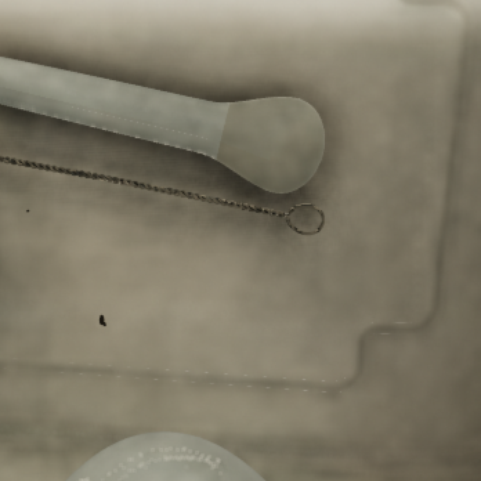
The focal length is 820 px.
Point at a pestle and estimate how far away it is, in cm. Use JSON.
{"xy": [295, 129], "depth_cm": 21.2}
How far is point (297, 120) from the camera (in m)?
0.213
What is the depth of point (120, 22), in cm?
23.5
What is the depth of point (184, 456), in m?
0.097
